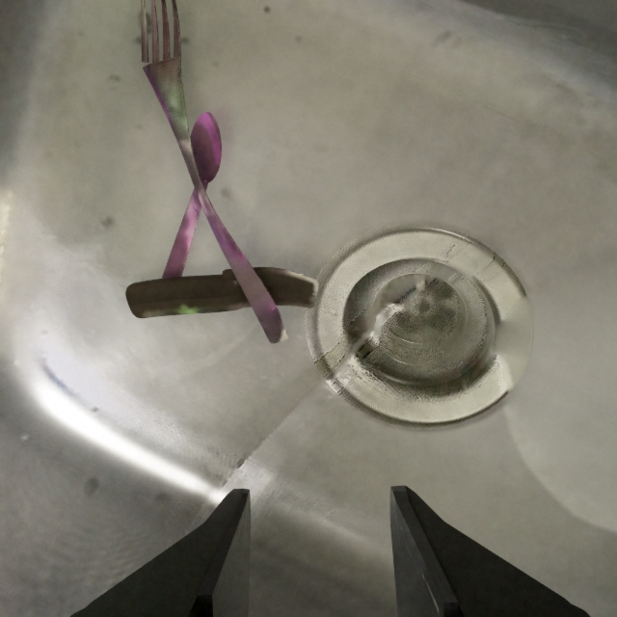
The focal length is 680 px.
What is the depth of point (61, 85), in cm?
35.5
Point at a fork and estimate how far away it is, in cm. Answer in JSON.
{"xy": [172, 74], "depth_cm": 33.8}
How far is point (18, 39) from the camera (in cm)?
33.2
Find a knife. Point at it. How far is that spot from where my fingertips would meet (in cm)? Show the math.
Where the fingertips would meet: at (323, 532), depth ≈ 19.2 cm
Knife: at (192, 290), depth ≈ 38.3 cm
Ahead = object depth - fingertip depth = 38.3 - 19.2 = 19.1 cm
Right of the fingertips ≈ -6.9 cm
Down from the fingertips ≈ -7.3 cm
Distance = sqrt(ahead^2 + right^2 + down^2) = sqrt(19.1^2 + (-6.9)^2 + (-7.3)^2) = 21.6 cm
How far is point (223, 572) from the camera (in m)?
0.140
